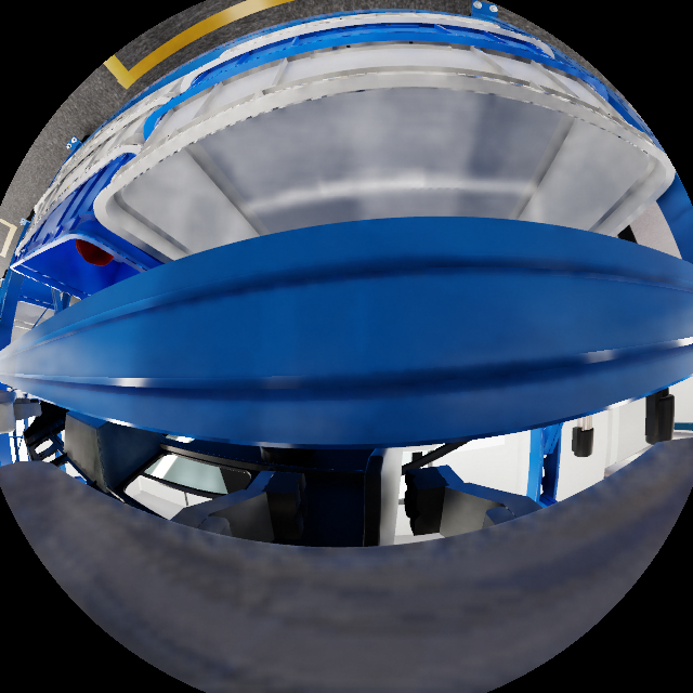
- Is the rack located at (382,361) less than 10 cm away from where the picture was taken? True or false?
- true
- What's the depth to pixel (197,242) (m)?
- Looks like 0.250 m.
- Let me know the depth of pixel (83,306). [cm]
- 8.0 cm.
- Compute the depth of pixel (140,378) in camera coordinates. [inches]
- About 2.6 in.
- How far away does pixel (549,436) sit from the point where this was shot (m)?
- It's 0.347 m away.
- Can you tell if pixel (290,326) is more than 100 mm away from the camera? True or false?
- false
